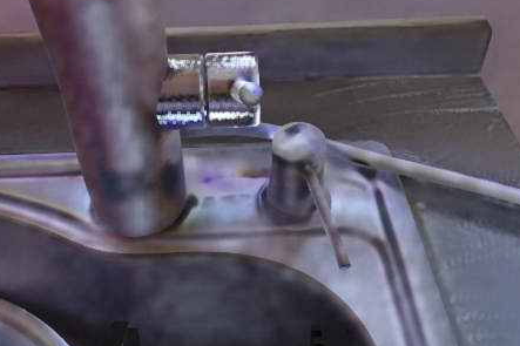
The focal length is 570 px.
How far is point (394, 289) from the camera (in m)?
0.303
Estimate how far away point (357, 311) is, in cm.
29.5
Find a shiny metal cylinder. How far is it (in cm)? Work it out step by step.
Pixel: (241, 74)
Opposite edges: (232, 53), (235, 127)
Size in the image = sqrt((235 - 232)^2 + (127 - 53)^2) = 74 px
Actual size: about 3.8 cm
Depth = focal length * actual size / size in the image = 570 * 3.8 / 74 = 29.3 cm
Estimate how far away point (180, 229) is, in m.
0.333
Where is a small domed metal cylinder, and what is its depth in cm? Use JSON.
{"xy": [290, 151], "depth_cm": 30.3}
